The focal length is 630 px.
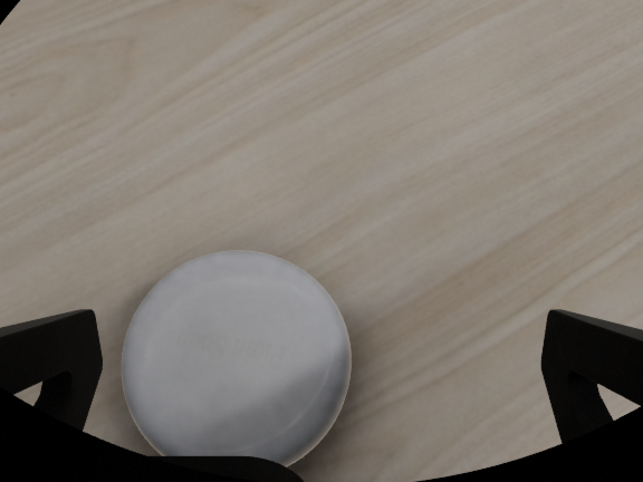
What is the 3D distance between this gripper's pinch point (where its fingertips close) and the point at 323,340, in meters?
0.043

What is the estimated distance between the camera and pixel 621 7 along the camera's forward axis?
0.257 m

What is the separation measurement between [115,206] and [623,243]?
0.183 metres

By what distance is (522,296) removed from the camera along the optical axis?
21.7 centimetres

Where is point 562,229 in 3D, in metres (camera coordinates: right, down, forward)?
(0.087, -0.004, 0.225)

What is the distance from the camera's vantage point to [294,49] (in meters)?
0.249

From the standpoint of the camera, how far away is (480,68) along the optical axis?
247 millimetres

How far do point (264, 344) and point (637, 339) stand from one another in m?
0.104

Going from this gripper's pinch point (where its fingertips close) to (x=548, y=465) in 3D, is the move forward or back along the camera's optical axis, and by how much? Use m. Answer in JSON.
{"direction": "back", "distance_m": 0.116}

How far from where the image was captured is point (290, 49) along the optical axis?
0.249 m

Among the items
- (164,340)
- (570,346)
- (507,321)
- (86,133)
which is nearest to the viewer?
(570,346)

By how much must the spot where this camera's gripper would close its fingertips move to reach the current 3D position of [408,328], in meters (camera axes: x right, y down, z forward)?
(0.029, 0.010, 0.081)

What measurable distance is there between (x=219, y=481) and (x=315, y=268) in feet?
0.667

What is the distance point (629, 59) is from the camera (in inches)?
9.78

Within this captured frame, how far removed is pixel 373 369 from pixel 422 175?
0.074m

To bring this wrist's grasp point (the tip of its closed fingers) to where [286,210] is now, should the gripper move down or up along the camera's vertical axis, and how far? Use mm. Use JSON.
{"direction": "up", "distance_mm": 31}

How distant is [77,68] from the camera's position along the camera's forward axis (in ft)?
0.806

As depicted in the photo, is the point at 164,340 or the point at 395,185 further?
the point at 395,185

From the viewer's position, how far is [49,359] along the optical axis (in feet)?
0.365

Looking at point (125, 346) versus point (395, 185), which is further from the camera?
point (395, 185)

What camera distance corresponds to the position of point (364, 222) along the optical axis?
22.6cm

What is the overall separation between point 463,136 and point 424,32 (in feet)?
0.158

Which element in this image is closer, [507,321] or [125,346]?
[125,346]

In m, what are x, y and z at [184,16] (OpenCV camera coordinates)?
(-0.055, -0.090, 0.254)

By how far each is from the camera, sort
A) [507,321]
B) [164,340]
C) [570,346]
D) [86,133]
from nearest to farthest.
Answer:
[570,346]
[164,340]
[507,321]
[86,133]

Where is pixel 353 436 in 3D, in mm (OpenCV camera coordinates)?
(10, 63, 202)

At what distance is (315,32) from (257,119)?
4.5cm
